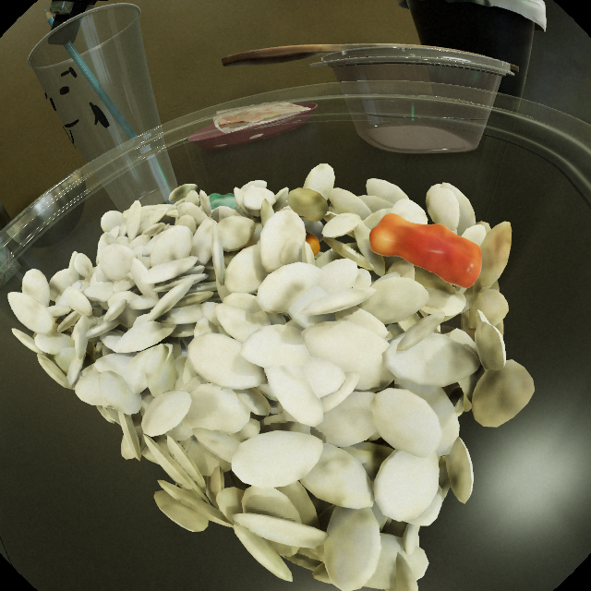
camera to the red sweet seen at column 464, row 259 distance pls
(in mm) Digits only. 50
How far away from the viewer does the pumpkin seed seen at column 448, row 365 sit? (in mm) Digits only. 40
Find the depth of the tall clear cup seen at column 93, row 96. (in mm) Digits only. 109
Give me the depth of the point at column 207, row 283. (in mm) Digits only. 83
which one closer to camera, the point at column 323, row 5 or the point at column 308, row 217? point at column 308, row 217
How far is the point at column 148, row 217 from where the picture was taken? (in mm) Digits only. 93
